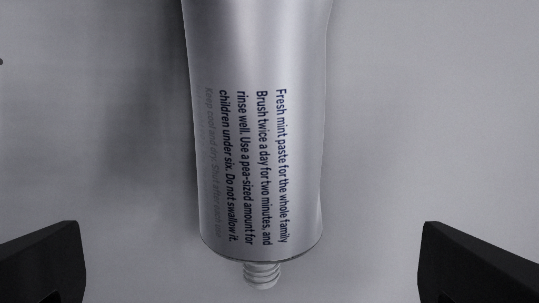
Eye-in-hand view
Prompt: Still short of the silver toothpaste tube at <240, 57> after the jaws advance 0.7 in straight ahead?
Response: yes

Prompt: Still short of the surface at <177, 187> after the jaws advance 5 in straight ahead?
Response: no

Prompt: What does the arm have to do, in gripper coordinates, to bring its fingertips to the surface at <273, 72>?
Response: right: 0.2 in / up: 0.9 in / forward: 1.4 in

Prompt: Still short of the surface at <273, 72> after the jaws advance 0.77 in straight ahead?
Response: yes

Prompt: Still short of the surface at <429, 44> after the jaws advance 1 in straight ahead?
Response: yes

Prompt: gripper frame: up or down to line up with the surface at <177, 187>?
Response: down

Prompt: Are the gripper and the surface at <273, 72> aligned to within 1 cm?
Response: no

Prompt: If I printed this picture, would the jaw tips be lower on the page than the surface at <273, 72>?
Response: yes

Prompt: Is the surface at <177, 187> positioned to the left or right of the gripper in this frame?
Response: left

